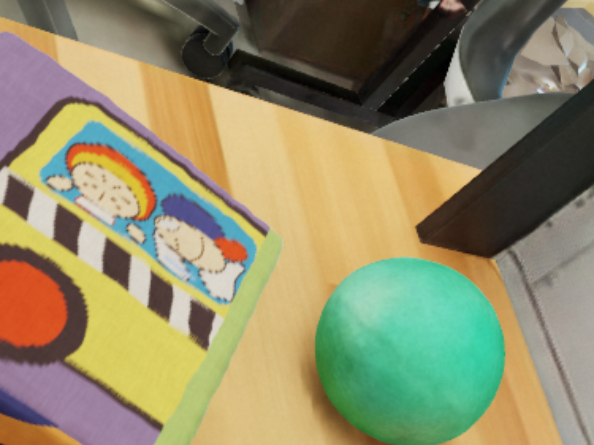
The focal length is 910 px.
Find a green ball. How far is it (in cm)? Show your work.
Position in the image: (425, 349)
Edges: (315, 351), (504, 351)
Span in pixels = 504 - 315 = 189 px
Real span ≈ 6.1 cm
Depth = focal length × real span / span in pixels = 910 × 6.1 / 189 = 29.4 cm
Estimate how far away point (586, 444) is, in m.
0.379
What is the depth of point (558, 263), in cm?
40.2
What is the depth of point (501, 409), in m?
0.372
